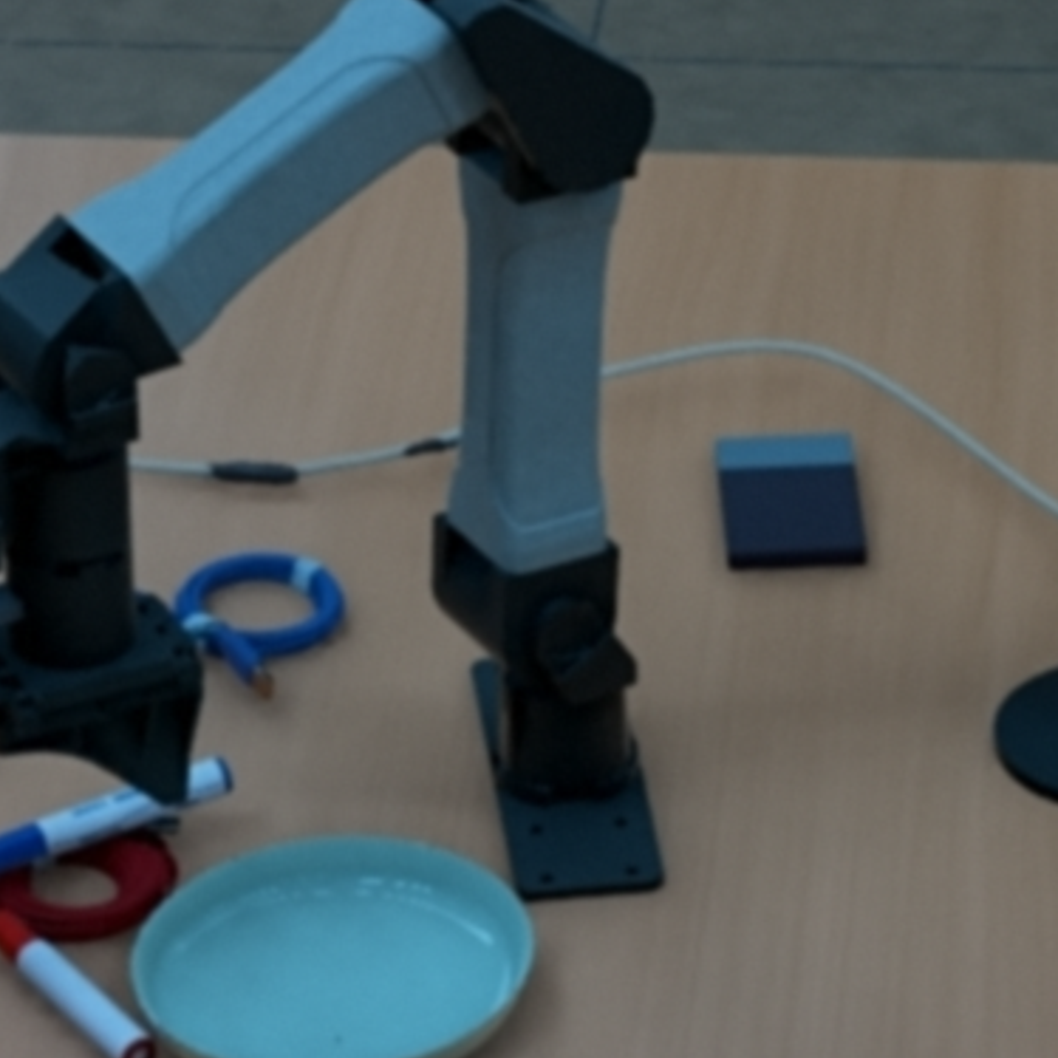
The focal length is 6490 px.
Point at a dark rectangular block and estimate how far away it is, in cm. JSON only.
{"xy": [768, 479], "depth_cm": 330.6}
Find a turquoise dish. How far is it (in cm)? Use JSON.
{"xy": [431, 934], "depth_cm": 298.3}
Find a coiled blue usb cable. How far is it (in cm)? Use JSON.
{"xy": [227, 643], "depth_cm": 316.5}
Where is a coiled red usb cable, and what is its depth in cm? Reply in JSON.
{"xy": [128, 864], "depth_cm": 303.1}
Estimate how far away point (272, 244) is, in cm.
283.5
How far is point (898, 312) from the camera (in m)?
3.473
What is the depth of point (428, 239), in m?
3.548
